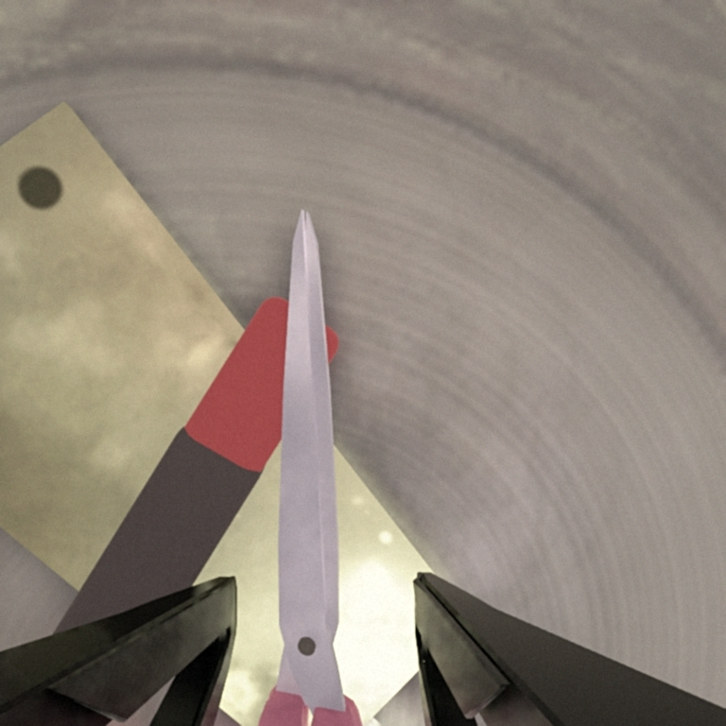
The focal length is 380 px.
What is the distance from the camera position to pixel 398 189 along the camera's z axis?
100 mm

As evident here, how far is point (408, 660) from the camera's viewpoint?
0.103 metres

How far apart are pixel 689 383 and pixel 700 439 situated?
17 millimetres

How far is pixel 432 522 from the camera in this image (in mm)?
108

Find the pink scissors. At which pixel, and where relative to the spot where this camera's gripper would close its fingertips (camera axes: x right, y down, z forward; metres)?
[315,495], offset (-0.002, -0.031, -0.011)

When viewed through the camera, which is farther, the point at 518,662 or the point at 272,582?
the point at 272,582

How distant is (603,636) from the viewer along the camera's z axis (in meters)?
0.116

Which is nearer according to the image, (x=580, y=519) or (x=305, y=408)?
(x=305, y=408)

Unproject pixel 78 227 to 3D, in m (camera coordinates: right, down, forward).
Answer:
(-0.067, -0.032, 0.091)

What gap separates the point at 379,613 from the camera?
102mm

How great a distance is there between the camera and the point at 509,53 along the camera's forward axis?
84mm

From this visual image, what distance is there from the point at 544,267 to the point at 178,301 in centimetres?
9.6

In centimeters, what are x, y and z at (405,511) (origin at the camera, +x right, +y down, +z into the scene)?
(1.2, 4.2, 10.7)

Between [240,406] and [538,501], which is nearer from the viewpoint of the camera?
[240,406]

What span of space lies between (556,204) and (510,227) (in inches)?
0.55

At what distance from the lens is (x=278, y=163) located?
0.097 meters

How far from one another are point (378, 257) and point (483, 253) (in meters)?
0.028

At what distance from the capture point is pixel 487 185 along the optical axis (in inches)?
4.02
